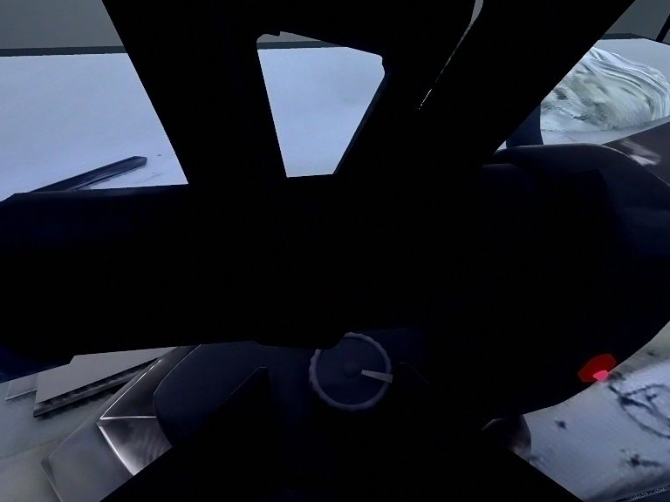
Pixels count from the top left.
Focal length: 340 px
distant one of point (349, 106), the long dark blade @ (69, 184) - Point (349, 106).
distant one of point (304, 470), point (659, 172) - Point (659, 172).
distant one of point (385, 478), point (21, 369) - Point (385, 478).
distant one of point (440, 347), point (8, 109) - Point (8, 109).
the long dark blade @ (69, 184) distance from point (8, 109) - 241 mm.
straight-line distance point (385, 478) to point (440, 347) - 44 mm.
point (21, 369) → point (349, 106) length - 426 mm.
